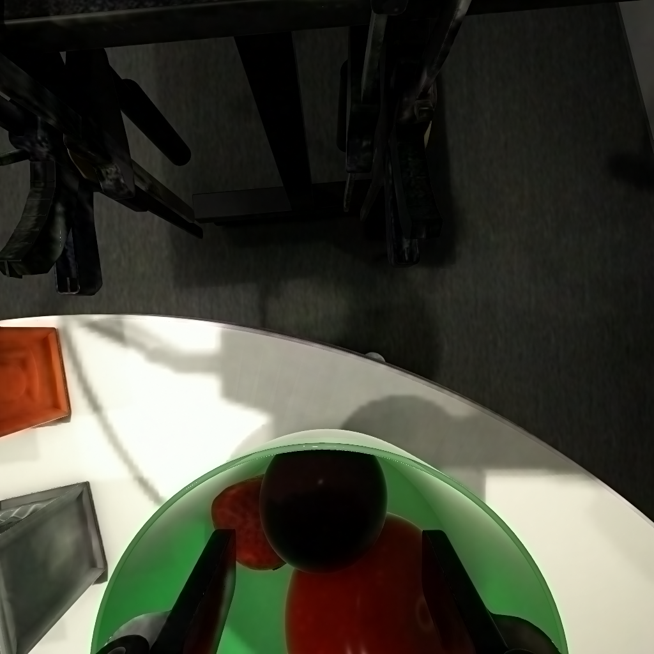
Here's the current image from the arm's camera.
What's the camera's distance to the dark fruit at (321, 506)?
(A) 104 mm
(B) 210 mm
A
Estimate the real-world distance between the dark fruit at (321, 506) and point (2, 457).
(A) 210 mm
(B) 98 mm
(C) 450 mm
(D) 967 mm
A
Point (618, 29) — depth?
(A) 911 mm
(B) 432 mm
A
